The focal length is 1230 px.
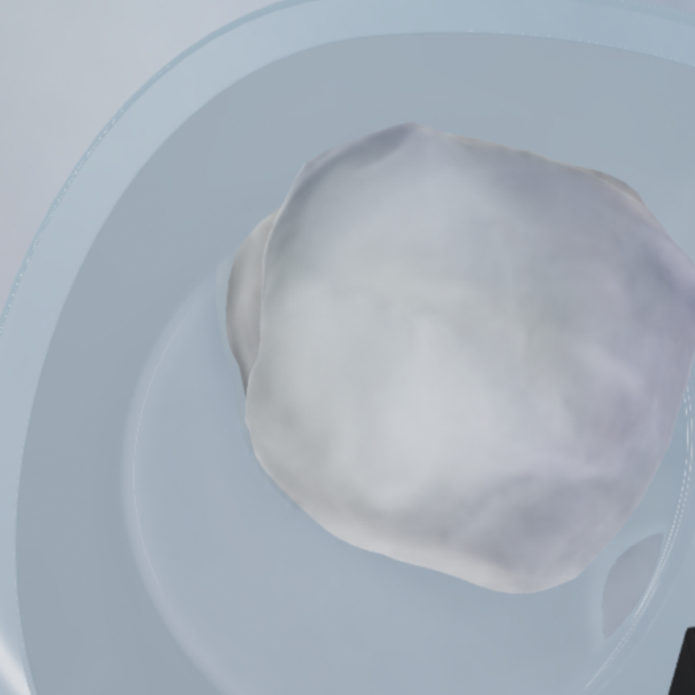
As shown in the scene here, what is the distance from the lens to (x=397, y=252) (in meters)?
0.227

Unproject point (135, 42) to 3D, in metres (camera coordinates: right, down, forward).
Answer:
(-0.056, -0.080, 0.314)

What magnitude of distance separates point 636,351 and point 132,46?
0.159 meters

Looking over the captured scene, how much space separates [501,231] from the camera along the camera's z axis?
0.226 meters

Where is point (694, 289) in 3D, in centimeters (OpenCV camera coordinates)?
(6.9, -1.2, 25.3)

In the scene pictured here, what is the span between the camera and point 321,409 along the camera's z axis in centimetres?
23.2

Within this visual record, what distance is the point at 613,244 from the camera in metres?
0.233

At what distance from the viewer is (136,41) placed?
314 millimetres

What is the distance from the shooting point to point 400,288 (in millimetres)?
224

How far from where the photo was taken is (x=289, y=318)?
0.237 meters

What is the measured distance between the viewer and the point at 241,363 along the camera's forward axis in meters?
0.308

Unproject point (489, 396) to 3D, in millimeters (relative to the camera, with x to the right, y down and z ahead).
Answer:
(25, 8, 221)

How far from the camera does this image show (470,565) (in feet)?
0.805

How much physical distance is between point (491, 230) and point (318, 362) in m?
0.040
